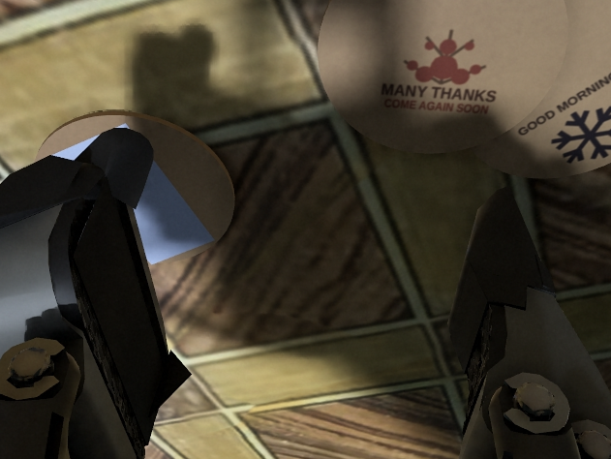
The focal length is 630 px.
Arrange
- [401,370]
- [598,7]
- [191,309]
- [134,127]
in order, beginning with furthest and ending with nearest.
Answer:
1. [401,370]
2. [191,309]
3. [134,127]
4. [598,7]

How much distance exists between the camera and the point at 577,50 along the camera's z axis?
0.140m

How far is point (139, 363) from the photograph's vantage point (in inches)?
4.62

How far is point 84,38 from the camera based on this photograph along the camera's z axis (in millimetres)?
141

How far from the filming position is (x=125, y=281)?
107 millimetres

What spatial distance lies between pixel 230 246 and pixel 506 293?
0.101 m

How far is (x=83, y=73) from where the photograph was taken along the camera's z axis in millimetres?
147

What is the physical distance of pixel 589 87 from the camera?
14.6cm

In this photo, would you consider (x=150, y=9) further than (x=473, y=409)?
Yes

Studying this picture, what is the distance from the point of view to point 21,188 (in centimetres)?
8.9

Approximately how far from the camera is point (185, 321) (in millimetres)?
215

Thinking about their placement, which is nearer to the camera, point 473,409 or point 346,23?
point 473,409

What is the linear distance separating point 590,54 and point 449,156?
40 mm

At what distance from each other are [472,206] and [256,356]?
0.099 meters

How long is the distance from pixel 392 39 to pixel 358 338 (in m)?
0.116

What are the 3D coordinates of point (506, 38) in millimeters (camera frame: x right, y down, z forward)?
(43, -41, 135)

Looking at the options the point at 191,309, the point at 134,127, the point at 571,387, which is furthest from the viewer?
the point at 191,309

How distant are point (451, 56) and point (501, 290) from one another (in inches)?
2.31

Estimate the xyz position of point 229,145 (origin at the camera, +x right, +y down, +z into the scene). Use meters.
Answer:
(-0.020, -0.022, 0.162)

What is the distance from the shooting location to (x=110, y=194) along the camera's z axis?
0.098m

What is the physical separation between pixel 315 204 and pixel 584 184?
0.240 feet

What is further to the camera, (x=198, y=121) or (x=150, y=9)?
(x=198, y=121)

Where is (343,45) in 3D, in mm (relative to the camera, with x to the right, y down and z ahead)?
(8, -40, 139)
